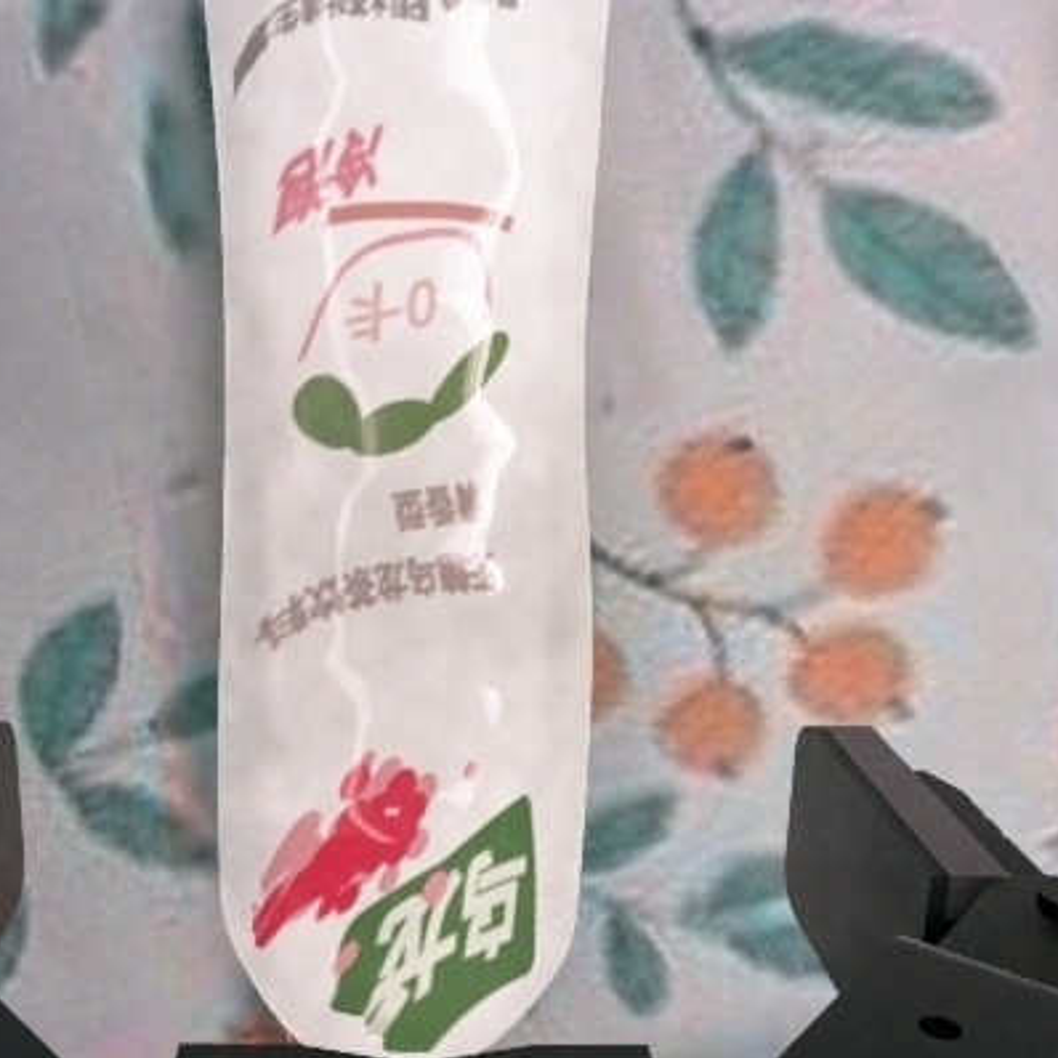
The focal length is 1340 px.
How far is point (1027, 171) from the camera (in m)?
0.230
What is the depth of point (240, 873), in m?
0.212
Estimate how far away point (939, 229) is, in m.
0.233
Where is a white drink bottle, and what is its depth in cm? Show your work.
Location: (437, 423)
Edges: (223, 531), (589, 531)
Span in the image = 589 - 223 = 366 px
Real span: about 5.4 cm
Distance = focal length * real span / span in the image = 1340 * 5.4 / 366 = 19.8 cm
